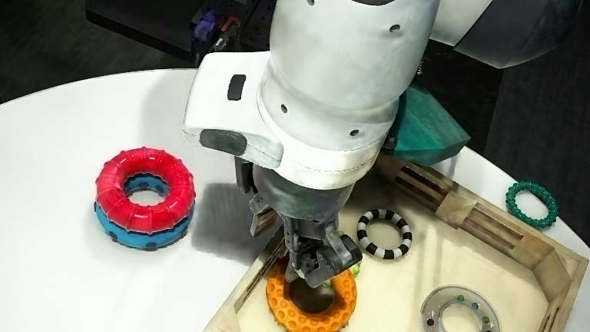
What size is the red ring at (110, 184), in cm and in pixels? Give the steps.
Physical size ≈ 9.1 cm
Edges: (107, 217), (183, 163)
Apparent size = √((183 - 107)² + (217 - 163)²) = 93 px
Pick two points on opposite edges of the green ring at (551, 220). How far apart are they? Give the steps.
Physical size ≈ 6.1 cm
Edges: (508, 190), (556, 217)
Apparent size = √((556 - 508)² + (217 - 190)²) = 55 px
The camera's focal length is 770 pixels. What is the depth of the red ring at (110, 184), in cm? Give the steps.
Distance = focal length × physical size / apparent size = 770 × 9.1 / 93 = 75.3 cm
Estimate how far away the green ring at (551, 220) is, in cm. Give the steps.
Distance = focal length × physical size / apparent size = 770 × 6.1 / 55 = 85.4 cm
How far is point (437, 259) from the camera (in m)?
0.82
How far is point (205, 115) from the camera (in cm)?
48.5
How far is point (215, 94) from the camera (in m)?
0.49
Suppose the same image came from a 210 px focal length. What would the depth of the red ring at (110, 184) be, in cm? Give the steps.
Distance = focal length × physical size / apparent size = 210 × 9.1 / 93 = 20.5 cm
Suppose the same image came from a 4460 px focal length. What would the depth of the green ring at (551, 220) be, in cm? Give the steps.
Distance = focal length × physical size / apparent size = 4460 × 6.1 / 55 = 494.7 cm
